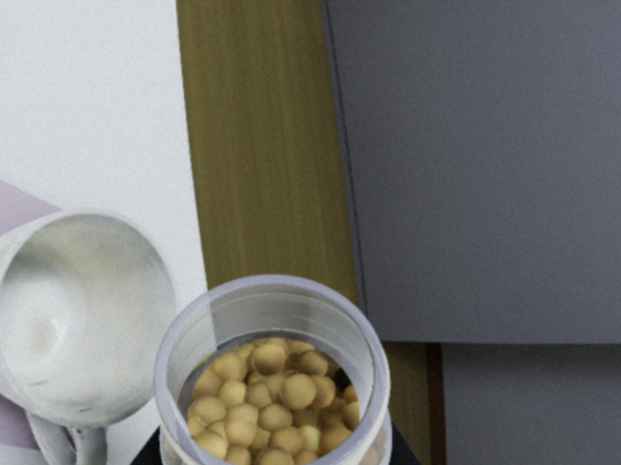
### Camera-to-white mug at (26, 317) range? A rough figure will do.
0.2 metres

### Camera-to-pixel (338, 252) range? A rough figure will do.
1.8 metres

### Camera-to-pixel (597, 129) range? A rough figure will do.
1.3 metres

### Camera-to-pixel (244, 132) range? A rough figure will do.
1.4 metres

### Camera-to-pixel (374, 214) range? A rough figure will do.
1.8 metres

